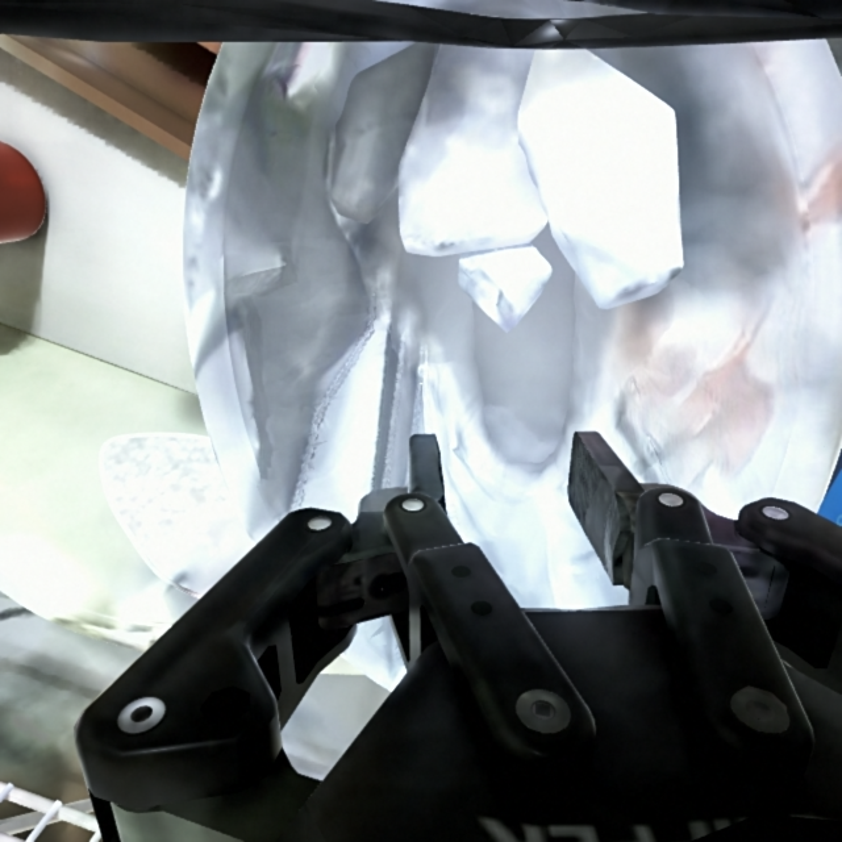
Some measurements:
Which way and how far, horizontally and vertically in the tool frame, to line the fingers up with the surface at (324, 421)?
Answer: Left by 59 mm, down by 23 mm.
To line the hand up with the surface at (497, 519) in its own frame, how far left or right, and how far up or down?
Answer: Right by 30 mm, down by 115 mm.
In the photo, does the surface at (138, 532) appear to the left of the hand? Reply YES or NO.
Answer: YES.
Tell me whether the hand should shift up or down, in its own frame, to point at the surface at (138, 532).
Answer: Down.
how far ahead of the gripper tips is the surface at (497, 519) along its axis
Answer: 161 mm.
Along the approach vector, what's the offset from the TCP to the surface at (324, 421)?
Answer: 90 mm.
